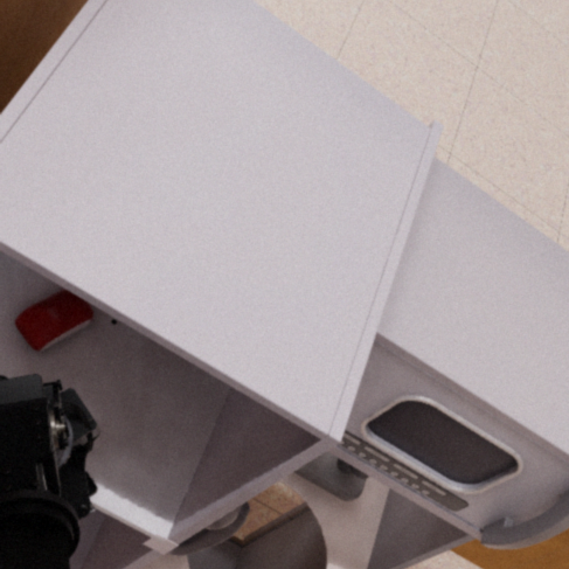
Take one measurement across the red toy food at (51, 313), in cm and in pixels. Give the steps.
Physical size: about 3.4 cm
Opposite edges: (43, 299), (65, 337)
Apparent size = sqrt((65 - 43)^2 + (337 - 299)^2) = 44 px
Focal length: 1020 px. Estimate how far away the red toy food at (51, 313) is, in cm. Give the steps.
Distance = focal length * physical size / apparent size = 1020 * 3.4 / 44 = 78.8 cm
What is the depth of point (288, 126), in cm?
68.9
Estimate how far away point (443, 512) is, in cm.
85.2
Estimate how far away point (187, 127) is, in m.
0.640
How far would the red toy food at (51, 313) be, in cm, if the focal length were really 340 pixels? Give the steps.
Distance = focal length * physical size / apparent size = 340 * 3.4 / 44 = 26.3 cm
